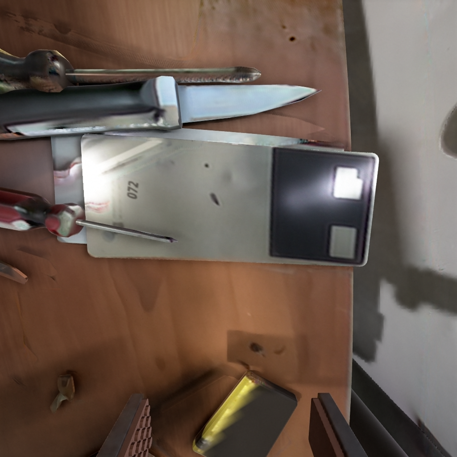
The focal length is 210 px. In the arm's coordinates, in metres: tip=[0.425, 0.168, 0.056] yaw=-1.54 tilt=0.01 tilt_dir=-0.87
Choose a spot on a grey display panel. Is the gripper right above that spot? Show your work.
Grey display panel: at (262, 211)
Going straight down, the gripper lands at: (229, 335)
Gap right in the picture: about 0.018 m
Gap up in the picture: about 0.078 m
Picture right, in the arm's axes = (cos(yaw), sin(yaw)) = (cos(-1.54), sin(-1.54)) = (0.031, -1.000)
Picture up, in the arm's axes = (-sin(yaw), cos(yaw)) = (1.000, 0.031)
Move = gap right * picture right + gap up * picture up = 0.018 * (0.031, -1.000) + 0.078 * (1.000, 0.031) = (0.079, -0.016) m
Goal = tip + move = (0.425, 0.168) + (0.079, -0.016) = (0.504, 0.152) m
Length of the move = sqrt(0.079^2 + (-0.016)^2) = 0.081 m
Lined up (within 0.02 m)? 0.081 >= 0.02, so no
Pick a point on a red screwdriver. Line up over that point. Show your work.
Red screwdriver: at (60, 219)
Going straight down, the gripper lands at: (229, 335)
Gap right in the picture: about -0.080 m
Gap up in the picture: about 0.075 m
Picture right, in the arm's axes = (cos(yaw), sin(yaw)) = (cos(-1.54), sin(-1.54)) = (0.031, -1.000)
Picture up, in the arm's axes = (-sin(yaw), cos(yaw)) = (1.000, 0.031)
Move = gap right * picture right + gap up * picture up = -0.080 * (0.031, -1.000) + 0.075 * (1.000, 0.031) = (0.073, 0.082) m
Goal = tip + move = (0.425, 0.168) + (0.073, 0.082) = (0.498, 0.250) m
Length of the move = sqrt(0.073^2 + 0.082^2) = 0.110 m
Lined up to begin with (within 0.02 m)? 0.110 >= 0.02, so no
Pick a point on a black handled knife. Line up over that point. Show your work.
Black handled knife: at (30, 108)
Going straight down, the gripper lands at: (229, 335)
Gap right in the picture: about -0.091 m
Gap up in the picture: about 0.127 m
Picture right, in the arm's axes = (cos(yaw), sin(yaw)) = (cos(-1.54), sin(-1.54)) = (0.031, -1.000)
Picture up, in the arm's axes = (-sin(yaw), cos(yaw)) = (1.000, 0.031)
Move = gap right * picture right + gap up * picture up = -0.091 * (0.031, -1.000) + 0.127 * (1.000, 0.031) = (0.124, 0.095) m
Goal = tip + move = (0.425, 0.168) + (0.124, 0.095) = (0.549, 0.263) m
Length of the move = sqrt(0.124^2 + 0.095^2) = 0.156 m
Lined up to begin with (within 0.02 m)? 0.156 >= 0.02, so no
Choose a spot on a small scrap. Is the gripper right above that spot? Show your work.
Small scrap: at (65, 387)
Going straight down, the gripper lands at: (229, 335)
Gap right in the picture: about -0.104 m
Gap up in the picture: about -0.032 m
Picture right, in the arm's axes = (cos(yaw), sin(yaw)) = (cos(-1.54), sin(-1.54)) = (0.031, -1.000)
Picture up, in the arm's axes = (-sin(yaw), cos(yaw)) = (1.000, 0.031)
Move = gap right * picture right + gap up * picture up = -0.104 * (0.031, -1.000) + (-0.032) * (1.000, 0.031) = (-0.035, 0.103) m
Goal = tip + move = (0.425, 0.168) + (-0.035, 0.103) = (0.390, 0.271) m
Length of the move = sqrt((-0.035)^2 + 0.103^2) = 0.109 m
Lined up (within 0.02 m)? 0.109 >= 0.02, so no
